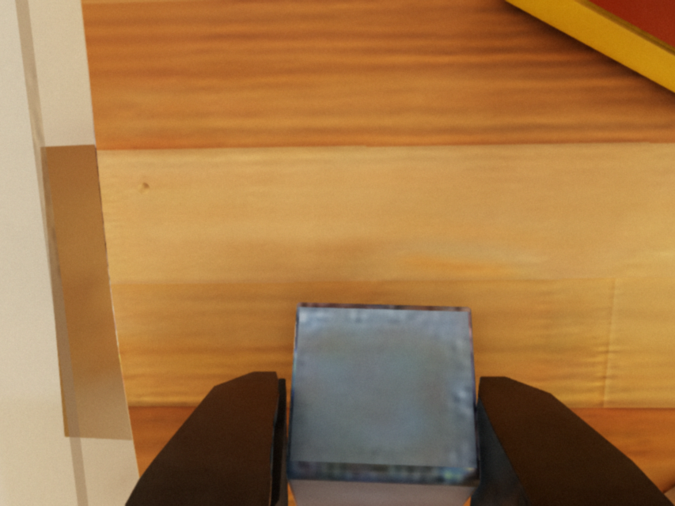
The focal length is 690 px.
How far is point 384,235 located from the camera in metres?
0.15

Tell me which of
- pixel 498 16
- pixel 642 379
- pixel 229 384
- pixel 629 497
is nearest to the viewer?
pixel 629 497

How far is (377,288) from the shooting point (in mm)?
155

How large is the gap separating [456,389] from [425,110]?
63 mm

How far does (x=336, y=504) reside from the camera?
0.12 metres

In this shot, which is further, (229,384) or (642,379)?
(642,379)

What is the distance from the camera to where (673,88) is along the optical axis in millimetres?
137

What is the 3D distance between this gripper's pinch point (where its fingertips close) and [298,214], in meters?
0.05

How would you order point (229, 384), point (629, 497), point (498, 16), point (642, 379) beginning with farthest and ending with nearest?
1. point (642, 379)
2. point (498, 16)
3. point (229, 384)
4. point (629, 497)

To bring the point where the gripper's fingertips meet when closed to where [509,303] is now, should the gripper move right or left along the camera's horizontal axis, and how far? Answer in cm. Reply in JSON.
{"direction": "right", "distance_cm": 3.2}

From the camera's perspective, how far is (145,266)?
15.5cm

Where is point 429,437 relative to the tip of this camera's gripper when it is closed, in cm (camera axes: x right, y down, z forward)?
(0.7, -0.1, -1.1)

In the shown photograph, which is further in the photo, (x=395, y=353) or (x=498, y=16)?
(x=498, y=16)

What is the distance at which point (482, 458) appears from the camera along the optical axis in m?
0.10

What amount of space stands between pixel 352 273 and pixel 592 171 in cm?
5.5

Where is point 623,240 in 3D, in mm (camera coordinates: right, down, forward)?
(62, -3, 151)

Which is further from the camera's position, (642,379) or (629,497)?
(642,379)

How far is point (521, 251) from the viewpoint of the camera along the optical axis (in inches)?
5.99

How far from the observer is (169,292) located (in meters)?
0.16

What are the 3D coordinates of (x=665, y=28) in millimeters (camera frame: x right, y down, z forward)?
(47, -32, 101)

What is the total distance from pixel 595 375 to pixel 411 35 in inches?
3.41

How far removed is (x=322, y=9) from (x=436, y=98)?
29 millimetres

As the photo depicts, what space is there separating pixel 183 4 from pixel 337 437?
91 mm

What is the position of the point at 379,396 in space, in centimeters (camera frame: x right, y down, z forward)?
(0.6, 2.2, 10.7)

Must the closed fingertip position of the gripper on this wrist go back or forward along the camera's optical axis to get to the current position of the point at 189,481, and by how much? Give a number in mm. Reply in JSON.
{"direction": "back", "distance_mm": 34}

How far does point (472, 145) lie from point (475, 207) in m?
0.01

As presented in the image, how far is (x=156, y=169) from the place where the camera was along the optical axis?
0.489 feet
